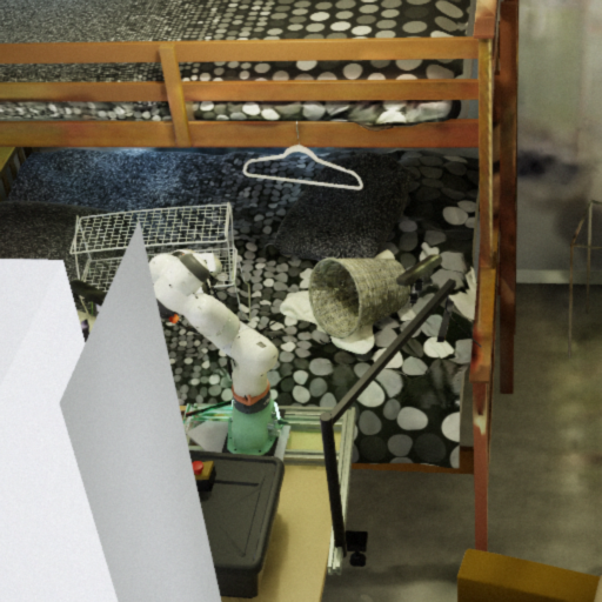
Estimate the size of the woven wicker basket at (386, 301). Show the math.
Physical size ≈ 35.5 cm
Opposite edges: (309, 298), (408, 298)
Size in the image = 408 - 309 = 99 px
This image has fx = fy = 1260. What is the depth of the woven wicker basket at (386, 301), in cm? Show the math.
Distance from the camera = focal length * physical size / size in the image = 1260 * 35.5 / 99 = 451.8 cm
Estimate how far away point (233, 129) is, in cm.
428.7
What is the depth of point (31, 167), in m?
5.518
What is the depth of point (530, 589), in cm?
371.4
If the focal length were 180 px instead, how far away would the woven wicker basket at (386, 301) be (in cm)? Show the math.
Distance from the camera = focal length * physical size / size in the image = 180 * 35.5 / 99 = 64.5 cm
